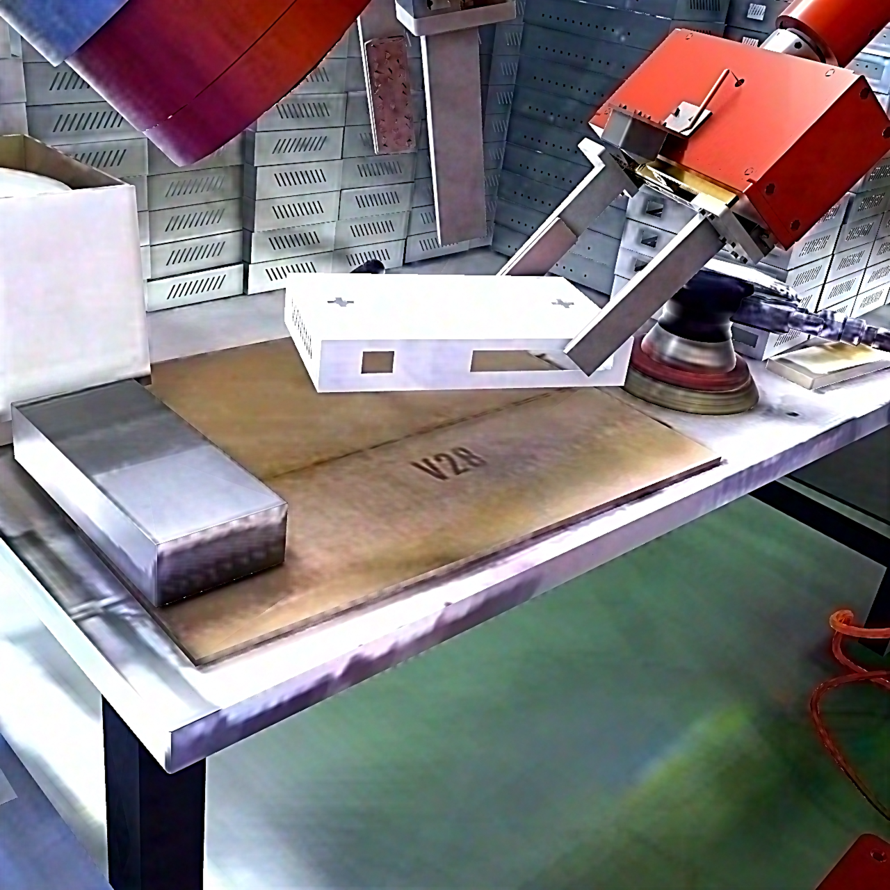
Would you mind estimating how wide the grey metal block at pixel (x=229, y=520) is in cm? Number only.

8.4

camera to the white box at pixel (x=415, y=313) distance pls
In cm, please. Number only.

52.4

